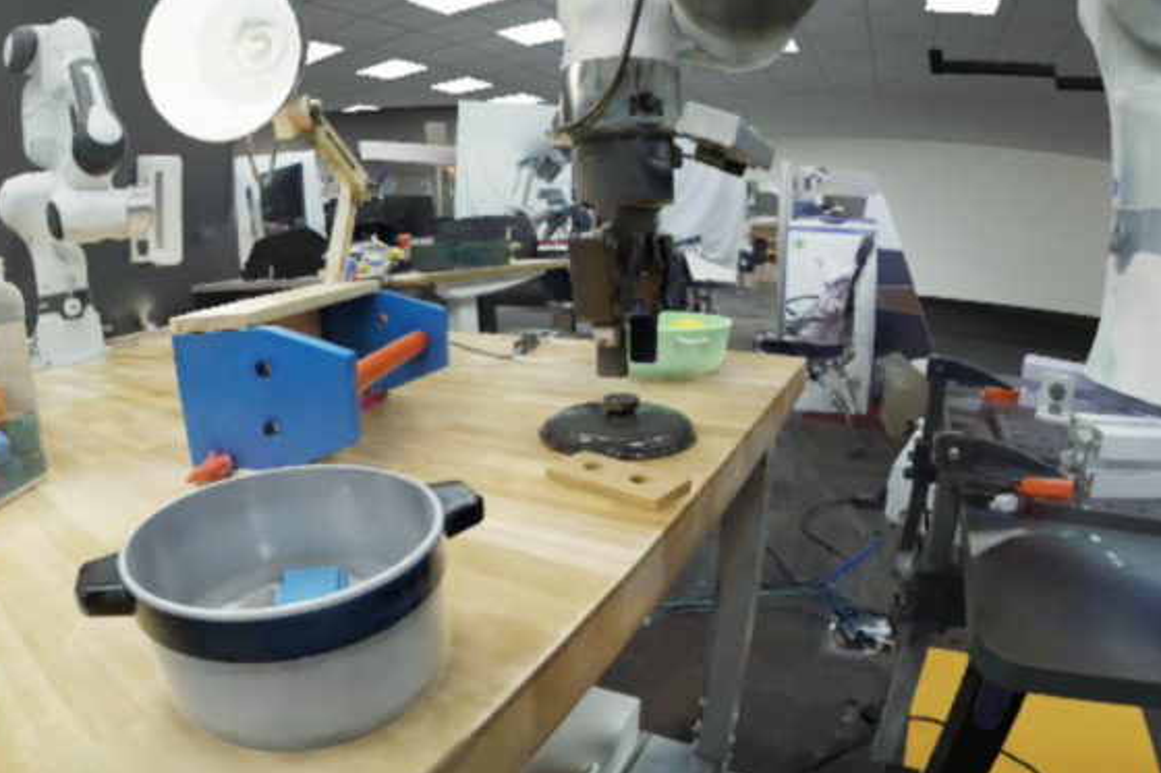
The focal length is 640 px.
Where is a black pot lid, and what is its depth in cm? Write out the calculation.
Location: (571, 430)
Opposite edges: (539, 427), (696, 427)
Apparent span = 696 − 539 = 157 px
Real span ≈ 12.1 cm
Distance = focal length × real span ÷ apparent span = 640 × 12.1 ÷ 157 = 49.3 cm
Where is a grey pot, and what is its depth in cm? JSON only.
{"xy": [210, 564], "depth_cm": 25.1}
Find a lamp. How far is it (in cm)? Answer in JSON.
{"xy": [193, 42], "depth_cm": 44.9}
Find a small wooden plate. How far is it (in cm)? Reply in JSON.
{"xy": [620, 475], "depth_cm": 39.2}
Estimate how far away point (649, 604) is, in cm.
32.7
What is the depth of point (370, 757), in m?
0.182
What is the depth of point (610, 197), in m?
0.413
